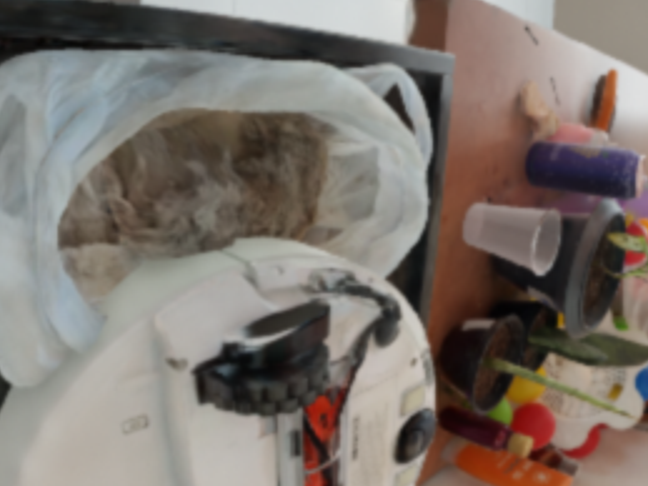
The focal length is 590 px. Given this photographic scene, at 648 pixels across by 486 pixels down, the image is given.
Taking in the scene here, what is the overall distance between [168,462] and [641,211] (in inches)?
31.87

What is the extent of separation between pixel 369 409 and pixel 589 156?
49.5 centimetres

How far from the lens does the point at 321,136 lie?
0.406 meters

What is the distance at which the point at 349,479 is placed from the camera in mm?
400

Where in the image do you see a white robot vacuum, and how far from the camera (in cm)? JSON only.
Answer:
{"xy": [176, 336], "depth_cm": 28.1}

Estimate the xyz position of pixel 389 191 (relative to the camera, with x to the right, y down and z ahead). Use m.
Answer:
(0.050, -0.039, 0.447)

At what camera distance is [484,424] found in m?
0.710

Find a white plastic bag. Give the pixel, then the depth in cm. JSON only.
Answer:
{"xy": [374, 201], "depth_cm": 45.1}

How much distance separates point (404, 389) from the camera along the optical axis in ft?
1.364

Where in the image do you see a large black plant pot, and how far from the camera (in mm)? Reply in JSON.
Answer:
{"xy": [569, 286], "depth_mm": 630}

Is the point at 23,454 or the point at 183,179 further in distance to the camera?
the point at 183,179

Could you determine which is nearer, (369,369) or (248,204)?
(248,204)

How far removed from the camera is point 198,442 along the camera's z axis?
300 millimetres

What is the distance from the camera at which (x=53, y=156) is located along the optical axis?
24.2cm

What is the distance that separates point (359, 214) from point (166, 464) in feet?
0.778

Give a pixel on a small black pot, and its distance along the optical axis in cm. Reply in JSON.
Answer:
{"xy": [471, 361], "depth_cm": 65.2}

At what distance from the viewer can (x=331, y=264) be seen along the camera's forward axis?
1.151ft

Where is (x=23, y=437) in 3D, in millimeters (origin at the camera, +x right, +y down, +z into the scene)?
(-150, 100, 258)

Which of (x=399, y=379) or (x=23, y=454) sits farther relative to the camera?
(x=399, y=379)

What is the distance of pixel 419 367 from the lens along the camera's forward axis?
1.382 feet

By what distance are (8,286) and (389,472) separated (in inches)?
12.27
